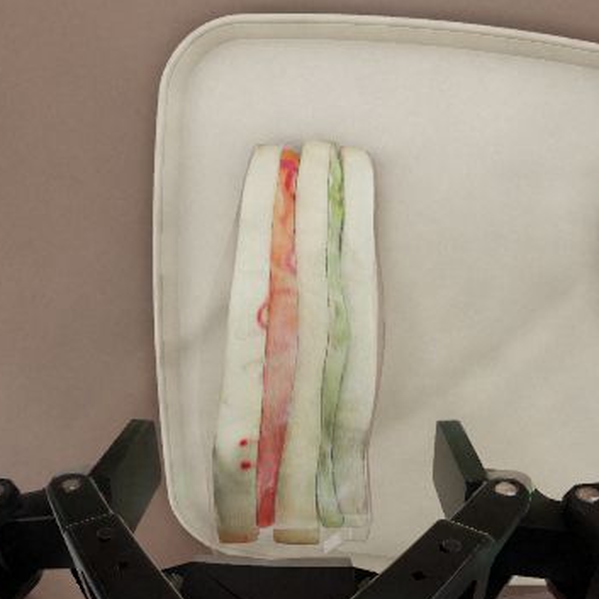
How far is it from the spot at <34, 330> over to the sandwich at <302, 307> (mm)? My estimate is 186 mm.
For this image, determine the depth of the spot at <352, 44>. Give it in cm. 19.4 cm or so.
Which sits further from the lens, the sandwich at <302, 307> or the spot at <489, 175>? That's the spot at <489, 175>.
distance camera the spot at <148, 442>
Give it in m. Somewhere near 0.145 m.
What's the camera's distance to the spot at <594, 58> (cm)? The spot at <594, 58> sits about 16.8 cm away.
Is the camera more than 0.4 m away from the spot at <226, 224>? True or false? false
